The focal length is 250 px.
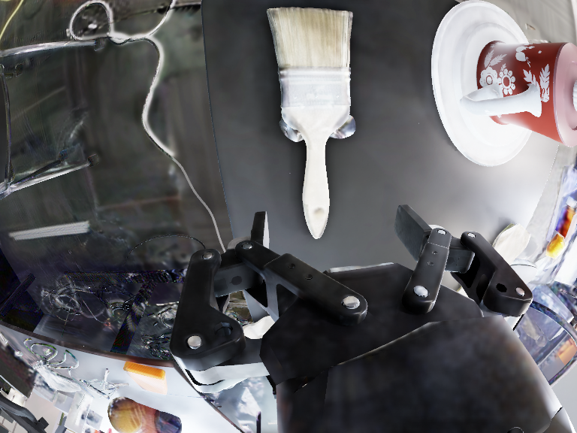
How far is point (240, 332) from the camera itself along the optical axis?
0.07 meters

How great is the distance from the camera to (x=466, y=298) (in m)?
0.08

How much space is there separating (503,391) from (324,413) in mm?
33

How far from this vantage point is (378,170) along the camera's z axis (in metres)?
0.23

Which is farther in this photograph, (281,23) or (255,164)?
(255,164)

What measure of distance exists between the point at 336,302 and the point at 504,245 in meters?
0.38

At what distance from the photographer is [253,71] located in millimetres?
178

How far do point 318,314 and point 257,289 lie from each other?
1.95 inches

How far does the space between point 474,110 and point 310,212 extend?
17.7cm

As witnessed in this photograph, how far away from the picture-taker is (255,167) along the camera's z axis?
21.7cm

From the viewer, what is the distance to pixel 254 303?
0.30m

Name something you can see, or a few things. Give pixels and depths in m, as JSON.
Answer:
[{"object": "white plate", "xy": [449, 47], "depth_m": 0.165}, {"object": "paint brush", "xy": [322, 90], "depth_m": 0.176}]

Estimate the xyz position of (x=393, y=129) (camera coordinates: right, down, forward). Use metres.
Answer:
(0.097, -0.080, 0.208)

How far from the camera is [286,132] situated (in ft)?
0.65

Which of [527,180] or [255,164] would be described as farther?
[527,180]

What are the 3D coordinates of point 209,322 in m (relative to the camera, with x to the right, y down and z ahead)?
(-0.025, 0.034, 0.073)

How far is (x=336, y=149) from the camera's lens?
0.703 ft

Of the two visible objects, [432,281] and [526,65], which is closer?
[432,281]
